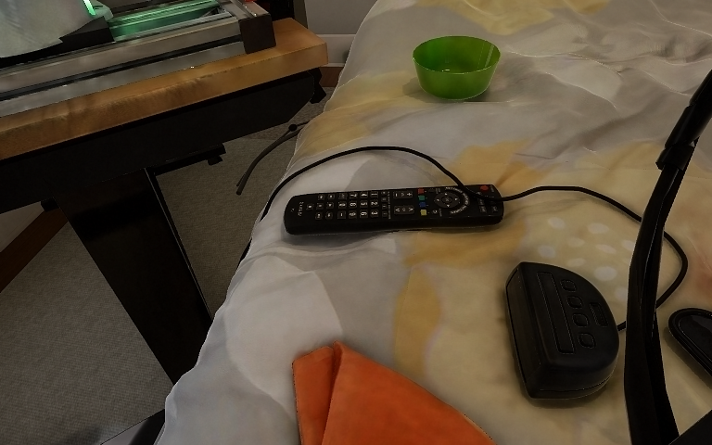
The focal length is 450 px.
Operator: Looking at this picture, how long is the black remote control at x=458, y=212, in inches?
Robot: Approx. 8.3 inches
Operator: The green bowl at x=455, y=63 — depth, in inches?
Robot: Approx. 27.2 inches
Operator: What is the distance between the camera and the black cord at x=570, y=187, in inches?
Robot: Approx. 17.1 inches
